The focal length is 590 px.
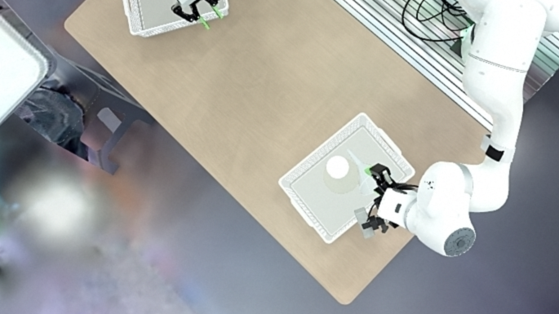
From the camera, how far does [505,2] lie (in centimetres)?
105.0

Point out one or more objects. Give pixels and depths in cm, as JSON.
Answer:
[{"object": "small white round lid", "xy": [338, 167], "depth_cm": 147.5}]

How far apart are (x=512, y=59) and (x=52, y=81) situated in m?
1.629

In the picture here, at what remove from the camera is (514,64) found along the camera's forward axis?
104.3cm

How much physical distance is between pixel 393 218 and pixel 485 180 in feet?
0.665

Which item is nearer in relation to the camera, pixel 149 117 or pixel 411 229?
pixel 411 229

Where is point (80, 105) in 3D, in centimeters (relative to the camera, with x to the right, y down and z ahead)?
(-69.3, -17.9, 208.9)

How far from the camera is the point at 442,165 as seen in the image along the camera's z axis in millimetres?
1157

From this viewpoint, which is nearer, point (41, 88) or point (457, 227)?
point (457, 227)

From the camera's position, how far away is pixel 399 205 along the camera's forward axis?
1.241 metres

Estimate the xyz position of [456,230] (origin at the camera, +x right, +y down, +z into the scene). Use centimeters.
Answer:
(33.7, 14.0, 112.3)

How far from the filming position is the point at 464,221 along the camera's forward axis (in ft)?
3.712

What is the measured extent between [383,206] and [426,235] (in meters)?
0.113

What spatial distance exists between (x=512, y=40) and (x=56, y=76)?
5.322ft

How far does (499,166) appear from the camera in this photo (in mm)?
1175

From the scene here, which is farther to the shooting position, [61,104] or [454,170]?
[61,104]

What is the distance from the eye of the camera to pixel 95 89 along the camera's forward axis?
82.34 inches

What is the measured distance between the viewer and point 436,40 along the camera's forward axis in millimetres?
1762
